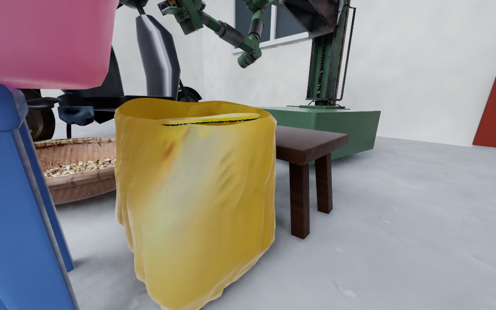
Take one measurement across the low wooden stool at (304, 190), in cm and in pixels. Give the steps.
Physical size ≈ 24.6 cm
Edges: (299, 237), (312, 129)
Size in the image = sqrt((312 - 299)^2 + (237 - 129)^2) = 109 px
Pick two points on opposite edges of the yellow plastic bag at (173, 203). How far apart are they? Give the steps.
Physical size ≈ 22.4 cm
Edges: (115, 203), (274, 205)
Size in the image = sqrt((274 - 115)^2 + (205 - 203)^2) = 159 px
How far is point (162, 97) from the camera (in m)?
1.349
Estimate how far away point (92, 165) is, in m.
0.706
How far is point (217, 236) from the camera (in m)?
0.216
